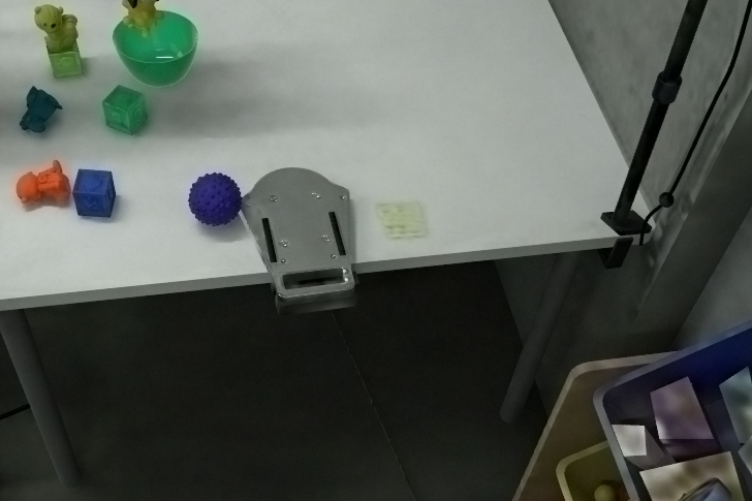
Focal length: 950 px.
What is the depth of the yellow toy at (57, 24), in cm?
161.7
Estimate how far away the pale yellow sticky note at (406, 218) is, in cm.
162.2
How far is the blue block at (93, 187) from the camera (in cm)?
154.9
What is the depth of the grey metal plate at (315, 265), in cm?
153.8
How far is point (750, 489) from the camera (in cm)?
128.4
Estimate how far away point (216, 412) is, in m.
2.226
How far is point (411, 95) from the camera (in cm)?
179.8
